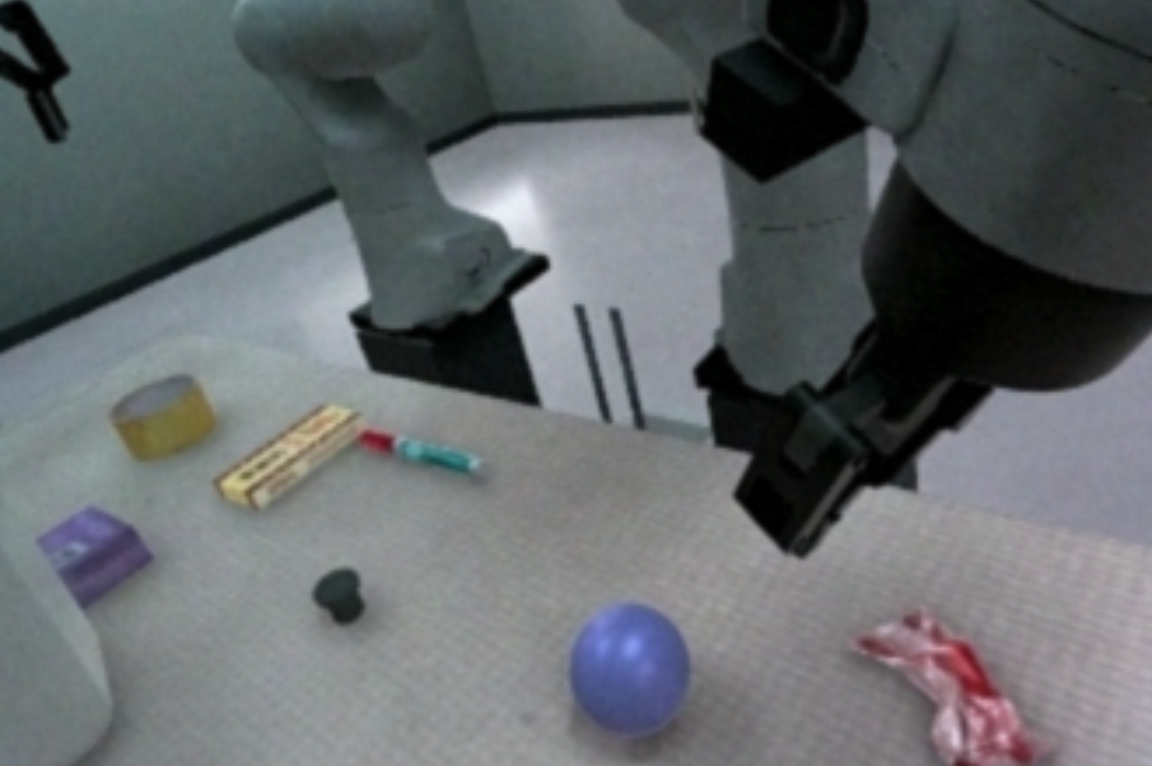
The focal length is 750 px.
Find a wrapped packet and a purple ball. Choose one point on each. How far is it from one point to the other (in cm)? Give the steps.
Wrapped packet: at (982, 736), depth ≈ 35.0 cm
Purple ball: at (607, 659), depth ≈ 37.0 cm
Difference across the image ≈ 17.7 cm
Depth difference = 37.0 - 35.0 = 2.0 cm
Total distance = sqrt(difference across the image^2 + depth difference^2) = sqrt(17.7^2 + 2.0^2) = 17.8 cm
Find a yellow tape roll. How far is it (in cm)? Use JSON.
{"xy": [152, 435], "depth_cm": 74.6}
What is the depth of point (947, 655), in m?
0.381
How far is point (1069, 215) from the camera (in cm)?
14.0
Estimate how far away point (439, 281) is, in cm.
87.4
